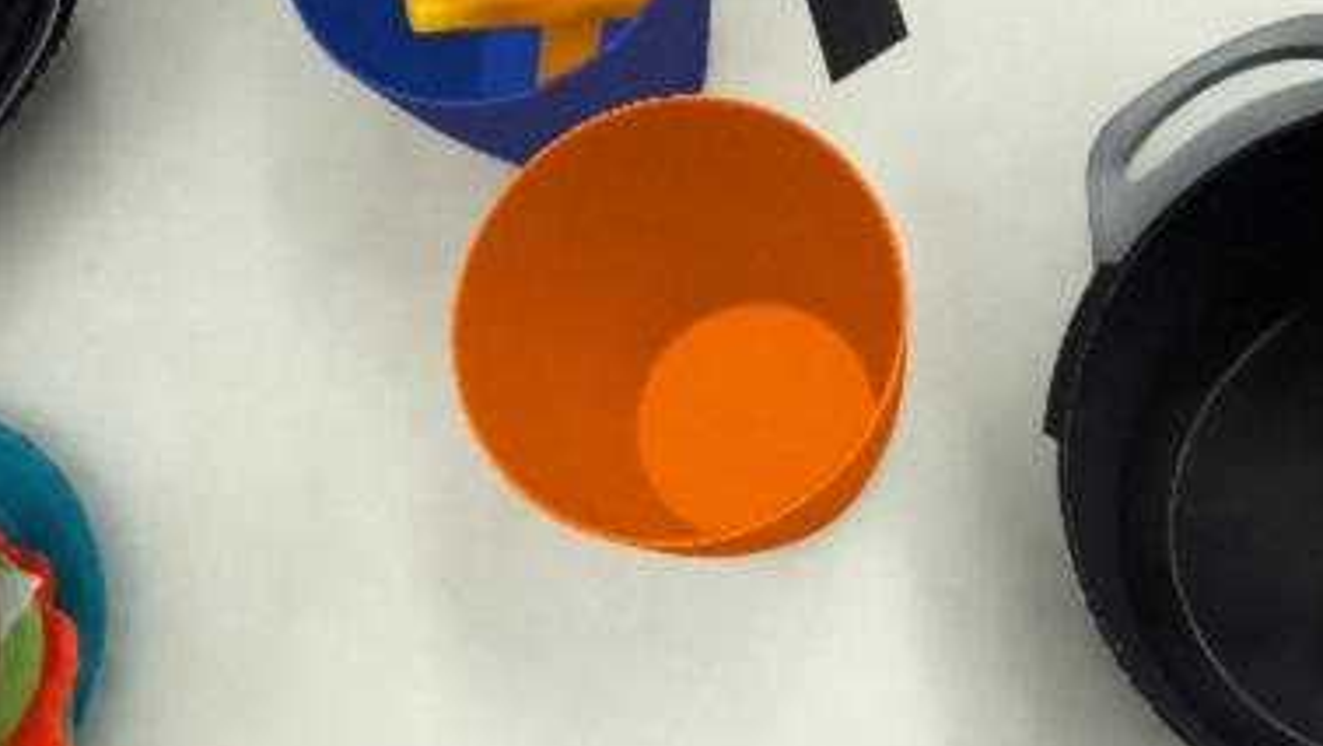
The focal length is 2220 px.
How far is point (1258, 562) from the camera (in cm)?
41.0
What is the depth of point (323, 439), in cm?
46.7
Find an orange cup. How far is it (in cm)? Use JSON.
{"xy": [642, 373], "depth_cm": 44.7}
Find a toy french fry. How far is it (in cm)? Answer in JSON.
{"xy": [533, 5], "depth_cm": 44.1}
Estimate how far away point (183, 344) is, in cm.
48.0
